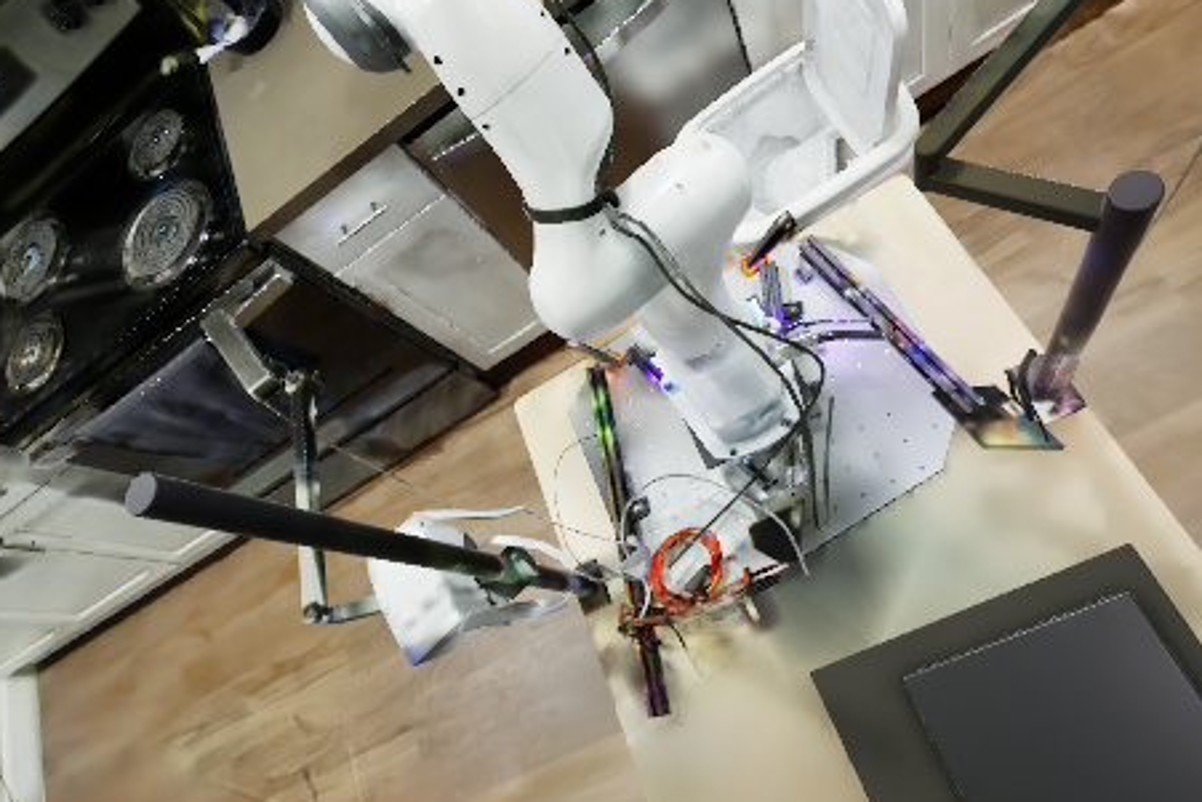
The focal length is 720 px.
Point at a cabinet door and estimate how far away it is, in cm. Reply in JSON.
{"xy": [459, 278], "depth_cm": 165.9}
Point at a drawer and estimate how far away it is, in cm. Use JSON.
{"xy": [339, 225], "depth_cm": 139.4}
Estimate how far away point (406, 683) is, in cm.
202.4
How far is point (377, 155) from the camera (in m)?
1.278
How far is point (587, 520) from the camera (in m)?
1.106
